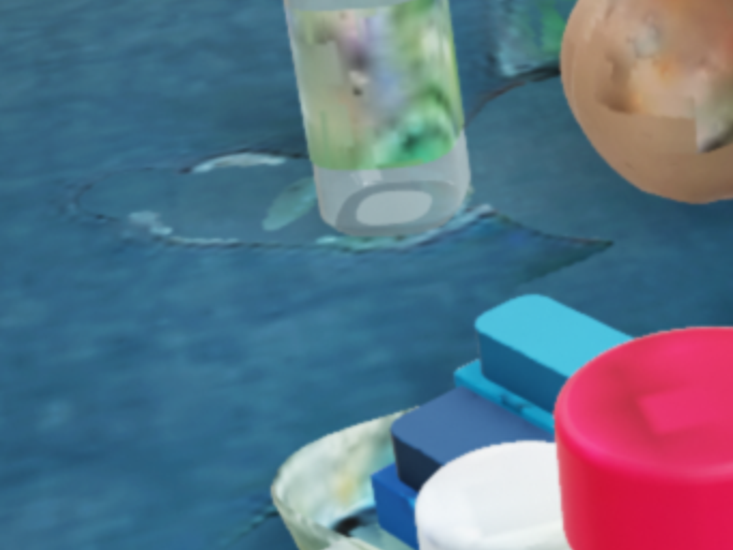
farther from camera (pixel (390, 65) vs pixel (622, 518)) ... pixel (390, 65)
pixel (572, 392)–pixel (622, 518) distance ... 18 mm
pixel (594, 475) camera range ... 231 mm
